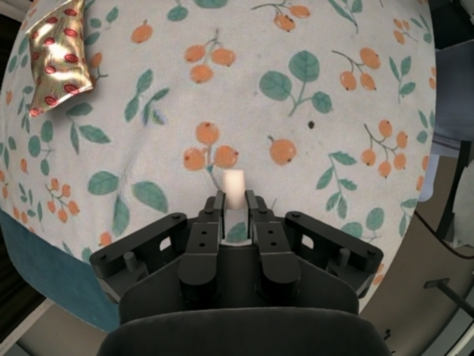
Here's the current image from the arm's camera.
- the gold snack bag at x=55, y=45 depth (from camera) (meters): 0.122
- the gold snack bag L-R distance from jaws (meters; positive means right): -0.192
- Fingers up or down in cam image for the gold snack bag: up
